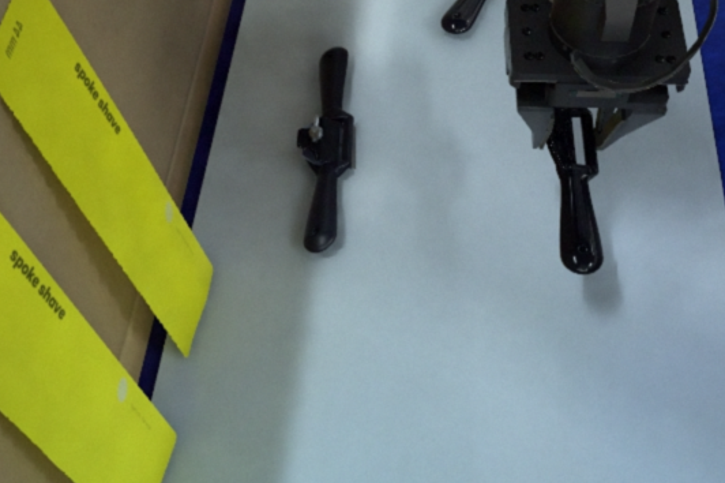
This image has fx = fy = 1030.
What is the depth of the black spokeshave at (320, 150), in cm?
78.2
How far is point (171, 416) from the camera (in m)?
0.650
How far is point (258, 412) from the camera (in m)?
0.648
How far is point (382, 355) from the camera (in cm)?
66.8
